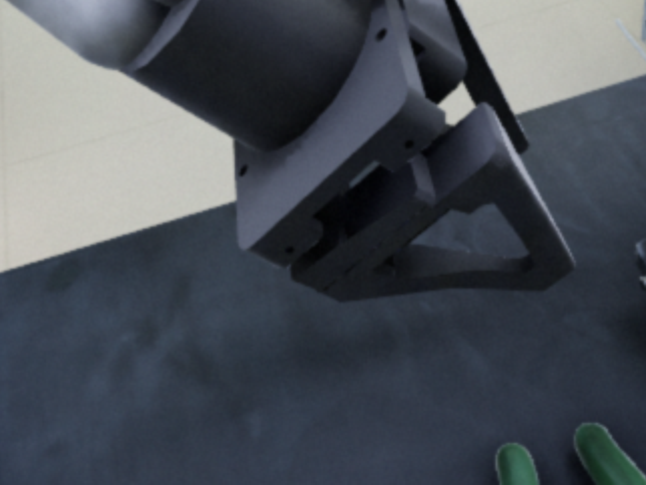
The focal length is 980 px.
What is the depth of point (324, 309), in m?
0.406
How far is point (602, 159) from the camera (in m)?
0.438
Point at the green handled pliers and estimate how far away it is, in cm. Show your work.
Pixel: (616, 463)
Edges: (590, 475), (621, 449)
Span in pixels = √((621 - 590)² + (475 - 449)²) = 40 px
Physical span ≈ 1.3 cm
Distance = focal length × physical span / span in pixels = 980 × 1.3 / 40 = 31.9 cm
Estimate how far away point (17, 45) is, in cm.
214.7
